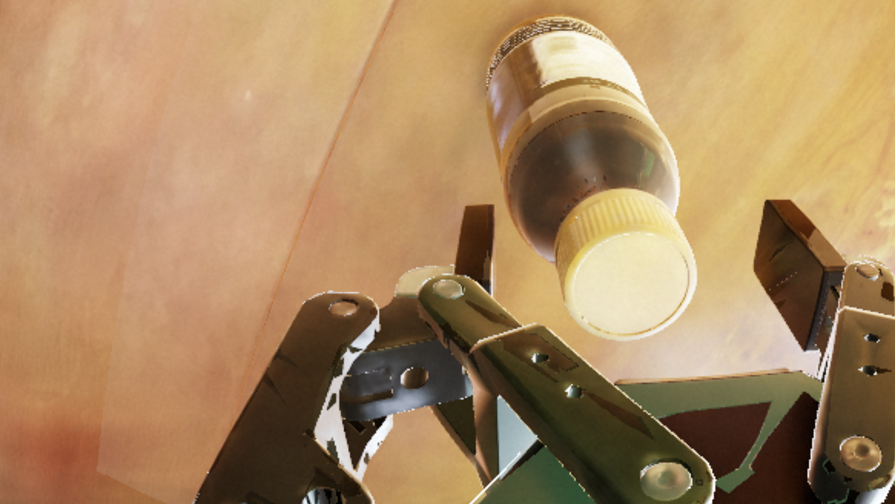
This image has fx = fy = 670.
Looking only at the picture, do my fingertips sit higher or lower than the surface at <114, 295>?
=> higher
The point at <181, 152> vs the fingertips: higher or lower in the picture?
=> higher
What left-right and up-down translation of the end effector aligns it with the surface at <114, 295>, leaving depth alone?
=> 292 millimeters left / 140 millimeters down
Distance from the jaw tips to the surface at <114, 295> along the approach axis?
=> about 181 millimeters
